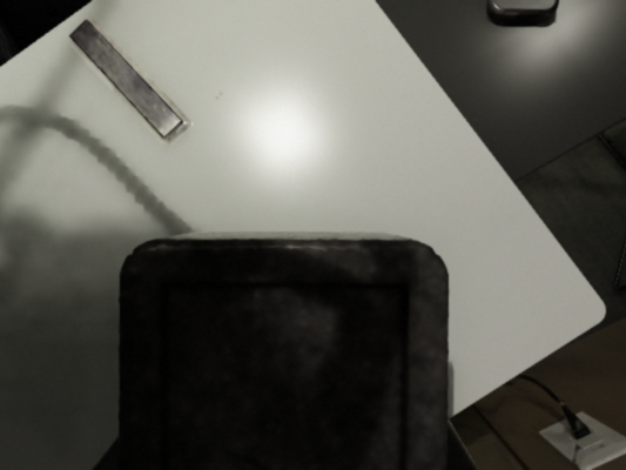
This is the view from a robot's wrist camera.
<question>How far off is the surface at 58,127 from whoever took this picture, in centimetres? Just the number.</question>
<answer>15.3</answer>
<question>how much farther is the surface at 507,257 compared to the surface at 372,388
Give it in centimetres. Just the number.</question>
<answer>6.9</answer>
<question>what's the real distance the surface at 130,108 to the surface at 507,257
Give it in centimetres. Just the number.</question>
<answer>14.5</answer>
